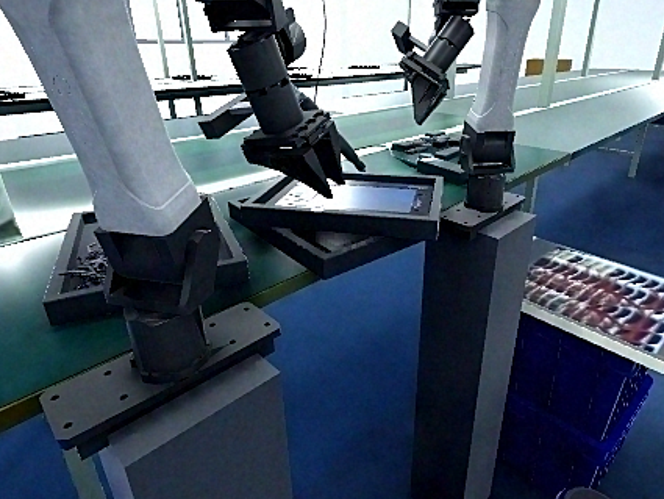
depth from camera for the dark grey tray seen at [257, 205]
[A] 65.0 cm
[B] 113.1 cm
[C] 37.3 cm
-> [A]
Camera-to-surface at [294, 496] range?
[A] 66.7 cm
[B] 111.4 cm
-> [B]
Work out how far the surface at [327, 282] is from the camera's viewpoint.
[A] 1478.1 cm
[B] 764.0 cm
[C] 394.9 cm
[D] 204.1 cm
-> [D]
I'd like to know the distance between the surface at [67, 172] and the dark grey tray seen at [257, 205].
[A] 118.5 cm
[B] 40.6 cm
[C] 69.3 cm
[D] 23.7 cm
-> [C]
